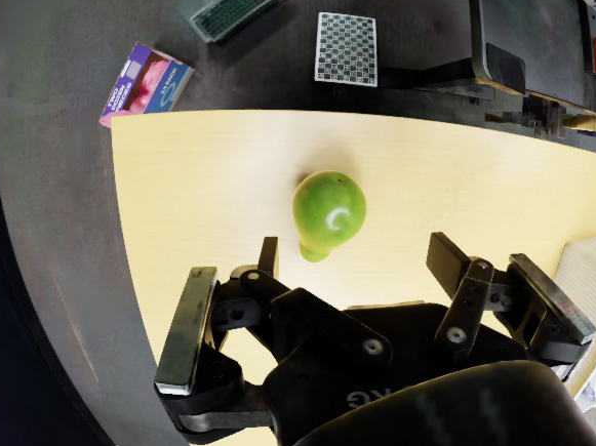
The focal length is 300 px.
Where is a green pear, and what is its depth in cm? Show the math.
Position in the image: (317, 198)
Edges: (322, 171), (337, 248)
Apparent span = √((337 − 322)² + (248 − 171)²) = 78 px
Physical span ≈ 6.7 cm
Depth = focal length × physical span ÷ apparent span = 300 × 6.7 ÷ 78 = 25.8 cm
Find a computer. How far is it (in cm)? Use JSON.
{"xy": [262, 0], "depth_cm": 79.1}
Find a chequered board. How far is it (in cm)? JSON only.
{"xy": [343, 52], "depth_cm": 82.8}
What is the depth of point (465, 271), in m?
0.118
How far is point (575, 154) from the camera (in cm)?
27.2
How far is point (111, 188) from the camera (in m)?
1.076
